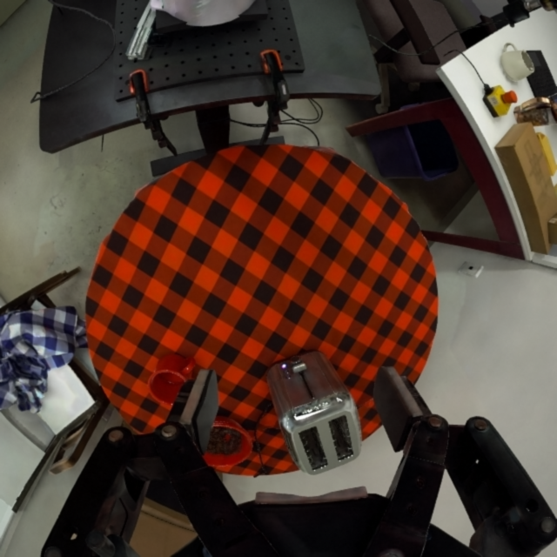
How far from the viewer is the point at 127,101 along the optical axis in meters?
0.332

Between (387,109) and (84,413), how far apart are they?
1.904m

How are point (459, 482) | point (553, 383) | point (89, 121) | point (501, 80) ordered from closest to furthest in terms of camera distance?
point (459, 482) < point (89, 121) < point (553, 383) < point (501, 80)

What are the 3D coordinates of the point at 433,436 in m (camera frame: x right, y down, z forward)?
(0.052, 0.053, 0.074)

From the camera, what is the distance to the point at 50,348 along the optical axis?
2.177 ft

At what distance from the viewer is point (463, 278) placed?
1.039 metres

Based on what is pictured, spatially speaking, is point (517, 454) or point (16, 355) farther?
point (16, 355)

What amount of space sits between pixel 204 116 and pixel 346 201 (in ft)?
1.256

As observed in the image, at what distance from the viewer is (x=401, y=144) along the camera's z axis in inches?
39.40

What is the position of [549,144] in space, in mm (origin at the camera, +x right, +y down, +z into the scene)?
(1093, -542, 652)

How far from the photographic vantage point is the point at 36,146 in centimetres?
95.9

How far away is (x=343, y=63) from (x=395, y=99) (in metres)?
1.216

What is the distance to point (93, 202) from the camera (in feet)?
3.635

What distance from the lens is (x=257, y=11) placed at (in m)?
0.286

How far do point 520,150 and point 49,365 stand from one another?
5.412 feet

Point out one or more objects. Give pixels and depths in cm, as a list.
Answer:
- red bowl (245, 450): 61.4 cm
- chair (71, 379): 70.7 cm
- red mug (169, 388): 56.8 cm
- silver toaster (321, 434): 47.3 cm
- flat carton (523, 168): 57.1 cm

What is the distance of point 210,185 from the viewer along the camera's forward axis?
51.7 cm

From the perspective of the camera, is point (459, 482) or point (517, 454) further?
point (517, 454)
